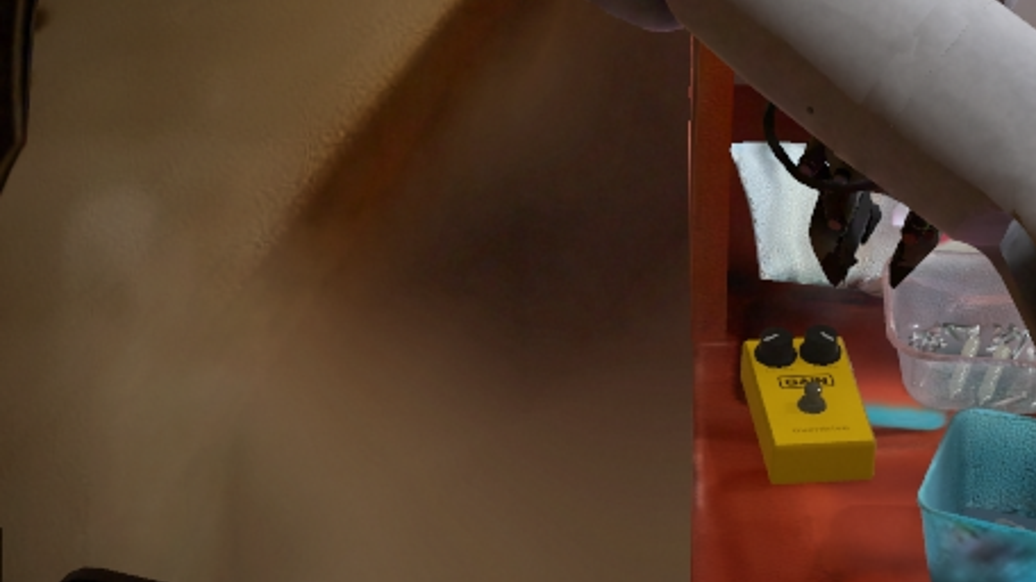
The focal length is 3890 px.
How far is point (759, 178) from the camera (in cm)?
233.6
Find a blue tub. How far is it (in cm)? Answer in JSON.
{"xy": [980, 474], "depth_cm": 215.0}
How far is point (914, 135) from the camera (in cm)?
160.2
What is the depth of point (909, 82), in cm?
159.8
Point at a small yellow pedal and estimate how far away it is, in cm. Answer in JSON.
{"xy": [812, 435], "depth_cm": 216.2}
